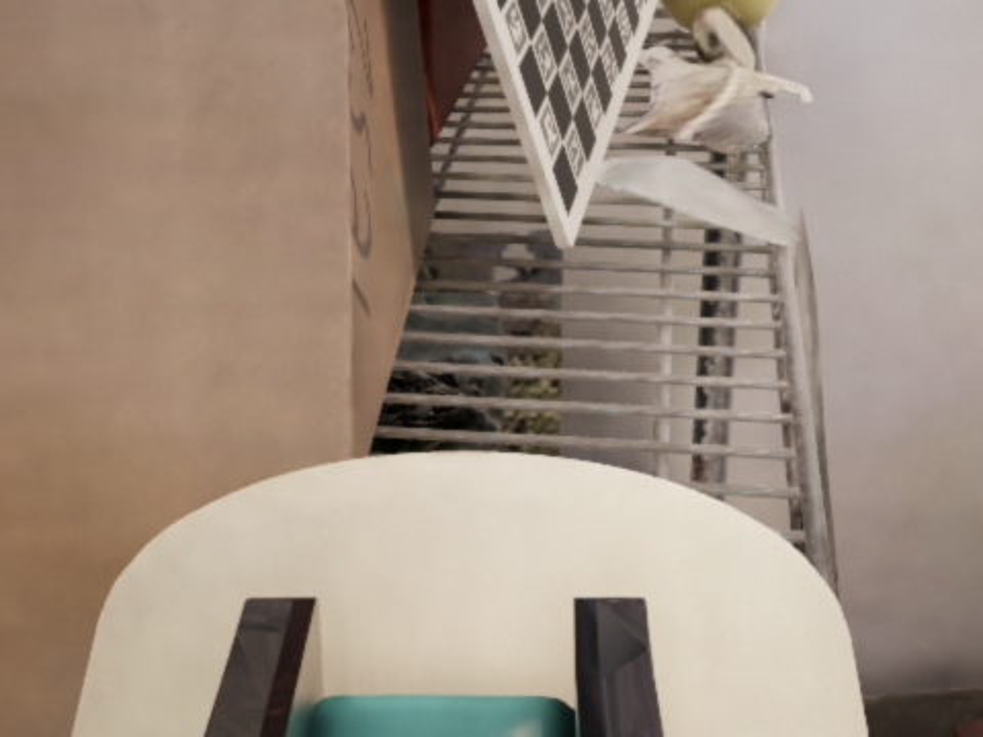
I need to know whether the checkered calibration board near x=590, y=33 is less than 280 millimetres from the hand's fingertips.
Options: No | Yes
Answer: No
